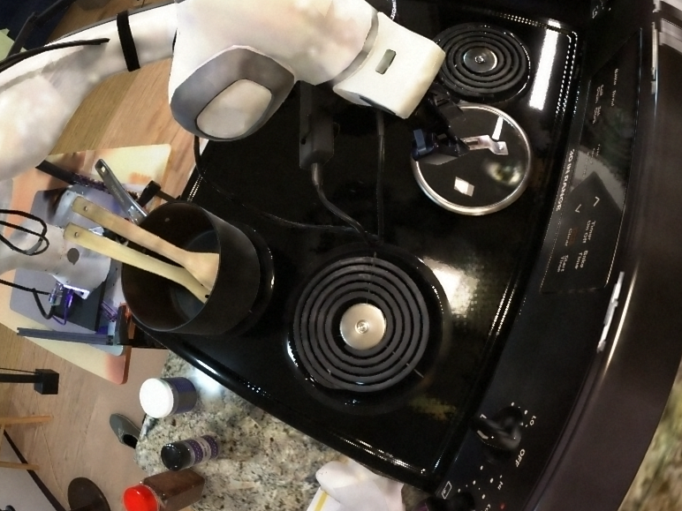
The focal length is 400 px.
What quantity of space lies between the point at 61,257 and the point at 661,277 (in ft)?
3.186

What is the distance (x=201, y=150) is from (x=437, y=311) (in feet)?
1.790

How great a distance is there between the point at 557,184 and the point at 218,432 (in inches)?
25.63

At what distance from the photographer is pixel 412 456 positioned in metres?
0.471

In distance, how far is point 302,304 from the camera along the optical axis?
0.548 metres

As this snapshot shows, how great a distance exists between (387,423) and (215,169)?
0.490 m

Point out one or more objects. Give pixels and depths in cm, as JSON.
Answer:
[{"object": "wooden spoon", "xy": [201, 260], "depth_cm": 53.2}]

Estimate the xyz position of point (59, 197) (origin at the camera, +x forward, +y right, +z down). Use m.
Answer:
(1.025, -0.879, -0.173)

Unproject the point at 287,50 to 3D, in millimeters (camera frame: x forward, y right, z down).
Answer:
(259, -39, -147)

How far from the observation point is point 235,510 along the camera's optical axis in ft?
1.875

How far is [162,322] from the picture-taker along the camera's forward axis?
522mm

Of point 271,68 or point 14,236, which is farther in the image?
point 14,236

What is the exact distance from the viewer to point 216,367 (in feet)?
1.867

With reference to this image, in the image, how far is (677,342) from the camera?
178 mm

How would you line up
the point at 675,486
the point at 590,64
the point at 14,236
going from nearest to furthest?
the point at 675,486
the point at 590,64
the point at 14,236

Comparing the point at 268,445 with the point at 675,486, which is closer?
the point at 675,486

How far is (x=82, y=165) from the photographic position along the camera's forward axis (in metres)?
1.046

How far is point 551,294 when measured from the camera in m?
0.285
